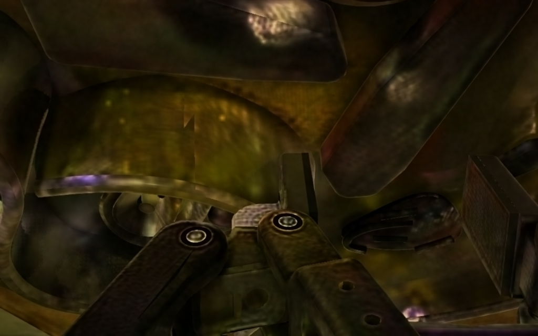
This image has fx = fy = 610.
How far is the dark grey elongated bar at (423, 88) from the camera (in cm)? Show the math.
Physical span: about 2.7 cm
Endpoints: (383, 57), (451, 109)
Span in pixels = sqrt((451 - 383)^2 + (109 - 57)^2) = 86 px
Depth = focal length * physical span / span in pixels = 610 * 2.7 / 86 = 19.2 cm
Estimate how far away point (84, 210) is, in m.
0.240
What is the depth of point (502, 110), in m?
0.206
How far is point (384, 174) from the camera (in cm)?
21.7
